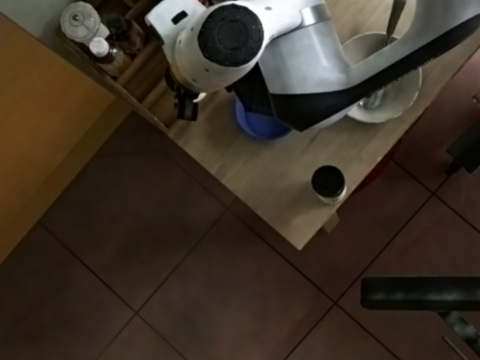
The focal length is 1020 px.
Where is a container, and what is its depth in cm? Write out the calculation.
Position in the image: (82, 19)
Edge pixels: (66, 35), (97, 14)
Apparent span = √((97 - 66)² + (35 - 14)²) = 37 px
Actual span ≈ 6.0 cm
Depth = focal length × actual span / apparent span = 1020 × 6.0 / 37 = 165.4 cm
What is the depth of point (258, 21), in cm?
110.0
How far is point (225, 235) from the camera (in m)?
2.614
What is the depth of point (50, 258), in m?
2.712
